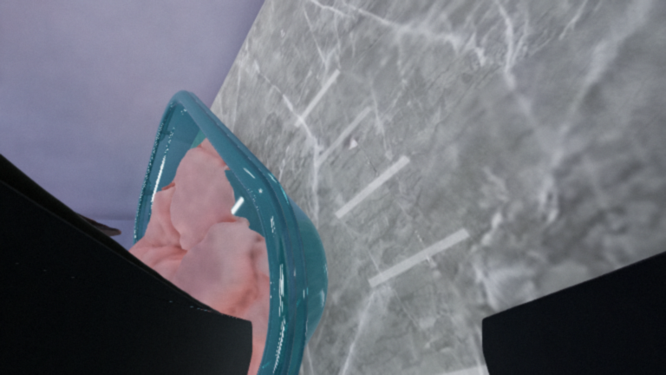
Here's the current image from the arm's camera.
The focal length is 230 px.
Can you tell if the spot at pixel (605, 262) is closer to the camera than the spot at pixel (397, 318)? Yes.
Can you tell me whether the spot at pixel (210, 7) or the spot at pixel (662, 177) is closer to the camera? That's the spot at pixel (662, 177).
What's the spatial distance between the spot at pixel (537, 101) and the spot at pixel (210, 7)? Best guess: 0.391 m.
camera to the spot at pixel (434, 316) longer than camera to the spot at pixel (155, 17)? No.
The spot at pixel (537, 101) is how far from the camera? That's 0.113 m.
Between the spot at pixel (155, 17) and the spot at pixel (662, 177), what's the distance? I'd say 0.467 m.
